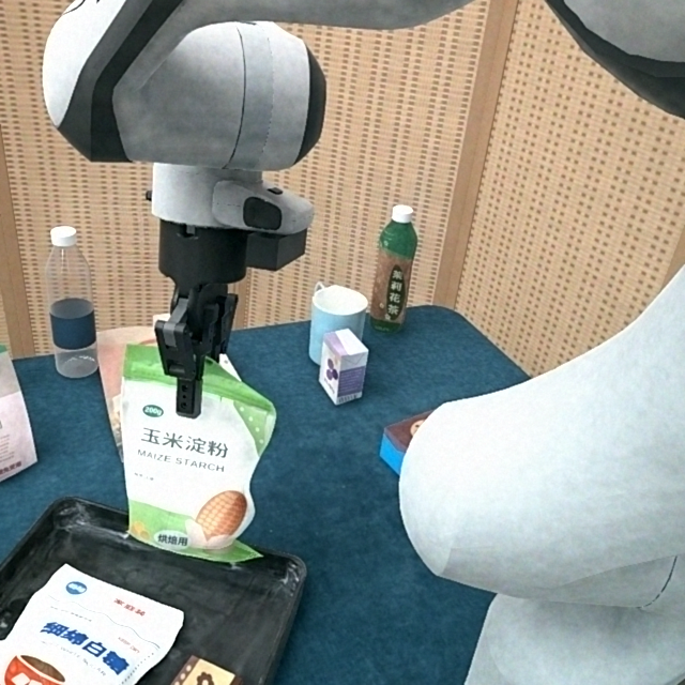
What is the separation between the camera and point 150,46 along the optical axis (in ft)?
1.181

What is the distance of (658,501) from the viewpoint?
0.288 m

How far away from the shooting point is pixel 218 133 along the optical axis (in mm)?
460

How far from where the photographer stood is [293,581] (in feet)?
2.420

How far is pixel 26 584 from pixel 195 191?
44.0 centimetres

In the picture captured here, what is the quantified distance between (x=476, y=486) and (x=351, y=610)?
0.441 metres

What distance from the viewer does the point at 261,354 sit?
112.5cm

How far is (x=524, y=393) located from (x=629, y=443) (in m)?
0.076

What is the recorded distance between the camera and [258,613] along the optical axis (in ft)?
2.345

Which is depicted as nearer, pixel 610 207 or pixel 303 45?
pixel 303 45

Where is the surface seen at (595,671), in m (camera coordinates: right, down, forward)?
(0.146, 0.190, 0.416)

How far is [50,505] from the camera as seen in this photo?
77.0 centimetres

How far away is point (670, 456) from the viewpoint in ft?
0.896

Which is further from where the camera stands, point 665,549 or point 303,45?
point 303,45

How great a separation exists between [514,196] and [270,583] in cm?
92.0

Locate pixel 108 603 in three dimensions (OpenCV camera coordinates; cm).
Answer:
(-22.5, 25.1, 69.5)

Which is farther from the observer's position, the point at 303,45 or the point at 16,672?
the point at 16,672
